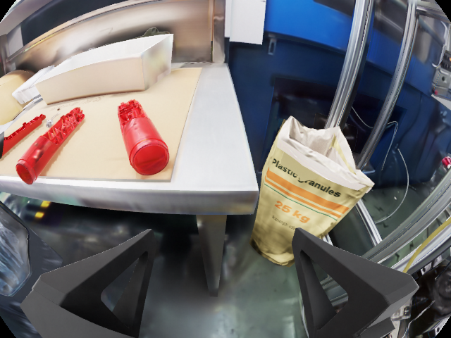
Measured left/right from the fingertips, the rectangular tray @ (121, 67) sits 7.6 inches to the left.
Laterally, point (118, 67) lies away from the gripper tips by 7.9 inches to the left.
The fingertips would draw even with point (168, 168) after a forward move of 2.5 inches.
Along where the gripper points, the separation between its tips and point (287, 134) is 15.8 inches.
To face the rectangular tray head-on, the arm should shift in its camera frame up.
